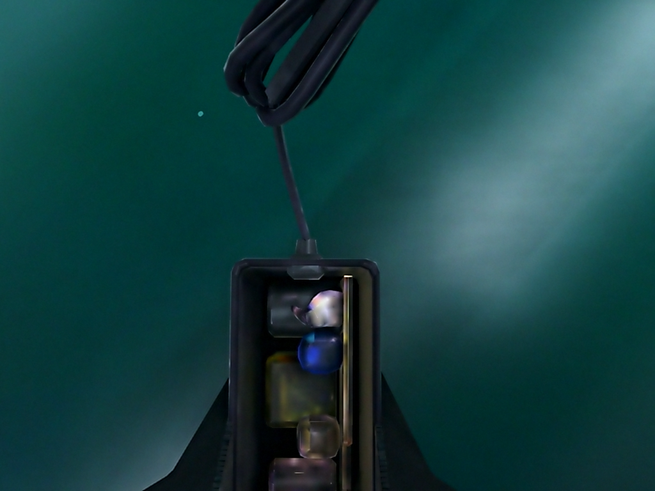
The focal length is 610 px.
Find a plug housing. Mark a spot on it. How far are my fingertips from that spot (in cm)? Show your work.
Where the fingertips would meet: pixel (308, 372), depth ≈ 12.1 cm
Plug housing: pixel (320, 368), depth ≈ 11.1 cm
Ahead = object depth - fingertip depth = 11.1 - 12.1 = -1.0 cm
Right of the fingertips ≈ 0.3 cm
Down from the fingertips ≈ -0.3 cm
Total distance = sqrt(ahead^2 + right^2 + down^2) = sqrt((-1.0)^2 + 0.3^2 + (-0.3)^2) = 1.1 cm
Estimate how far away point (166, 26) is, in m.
0.174
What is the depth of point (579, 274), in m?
0.167
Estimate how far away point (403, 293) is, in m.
0.167
